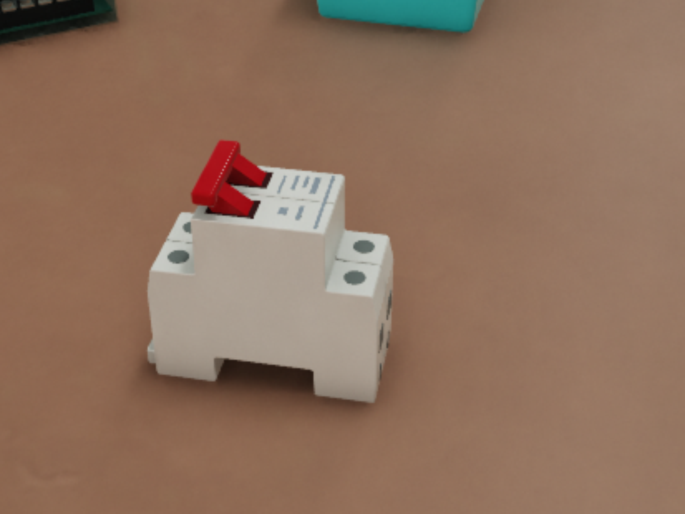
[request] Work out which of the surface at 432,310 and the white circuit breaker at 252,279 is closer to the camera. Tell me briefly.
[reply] The white circuit breaker at 252,279 is the nearer one.
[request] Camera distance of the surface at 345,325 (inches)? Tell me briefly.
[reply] It's 15.5in away.
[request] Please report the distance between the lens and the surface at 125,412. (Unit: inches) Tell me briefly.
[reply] Close to 16.2in.
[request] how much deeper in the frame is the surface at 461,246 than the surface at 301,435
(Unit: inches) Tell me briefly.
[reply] Roughly 3.5in farther from the camera.
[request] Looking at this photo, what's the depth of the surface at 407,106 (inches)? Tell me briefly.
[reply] Roughly 23.1in from the viewpoint.
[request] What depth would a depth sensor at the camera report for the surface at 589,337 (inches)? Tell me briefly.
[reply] 17.5in, roughly.
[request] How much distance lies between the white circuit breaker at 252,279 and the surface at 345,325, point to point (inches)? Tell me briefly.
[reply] Looks like 1.4in.
